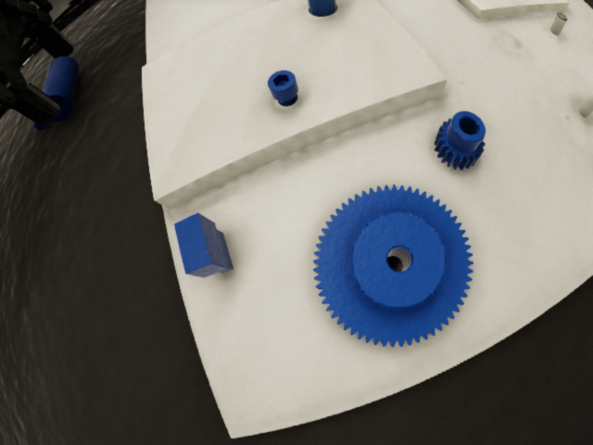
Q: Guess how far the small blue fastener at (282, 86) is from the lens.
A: around 117 mm
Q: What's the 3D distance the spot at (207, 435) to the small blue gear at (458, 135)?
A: around 172 mm
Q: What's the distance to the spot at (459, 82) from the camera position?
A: around 131 mm
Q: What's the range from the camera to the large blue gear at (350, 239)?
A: around 112 mm
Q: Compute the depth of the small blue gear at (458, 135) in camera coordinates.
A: around 104 mm
